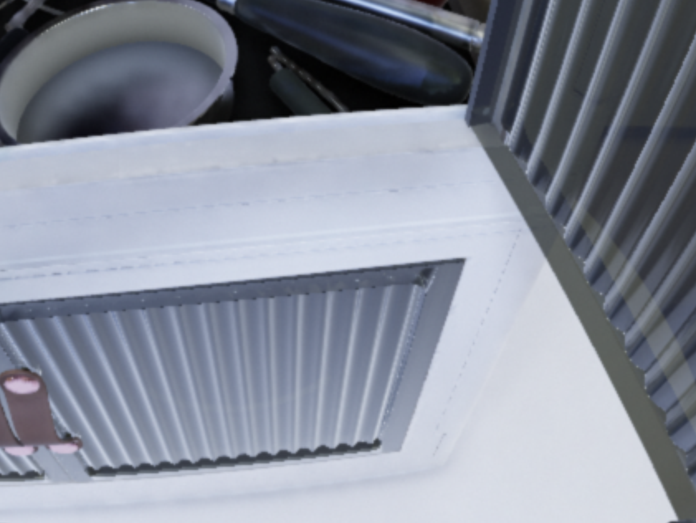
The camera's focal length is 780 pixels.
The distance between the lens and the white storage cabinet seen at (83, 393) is 0.349m.
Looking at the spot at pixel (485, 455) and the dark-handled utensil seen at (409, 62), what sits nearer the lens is the dark-handled utensil seen at (409, 62).
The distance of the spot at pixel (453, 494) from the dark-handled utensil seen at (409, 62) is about 0.317m.
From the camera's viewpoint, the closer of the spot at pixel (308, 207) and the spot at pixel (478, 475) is the spot at pixel (308, 207).
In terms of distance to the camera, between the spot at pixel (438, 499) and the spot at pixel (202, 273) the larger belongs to the spot at pixel (438, 499).
